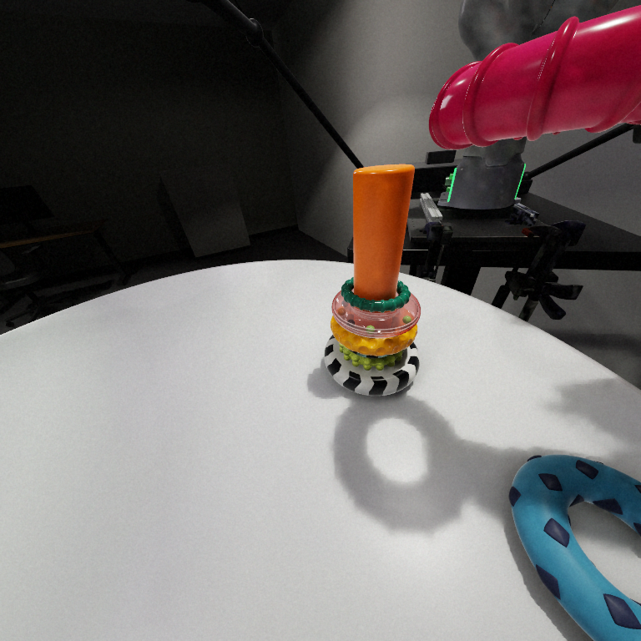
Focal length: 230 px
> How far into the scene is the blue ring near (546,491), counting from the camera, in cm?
14
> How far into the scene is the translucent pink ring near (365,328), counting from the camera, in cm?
19
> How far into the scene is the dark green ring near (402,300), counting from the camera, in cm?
19
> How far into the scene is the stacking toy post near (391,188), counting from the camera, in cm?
14
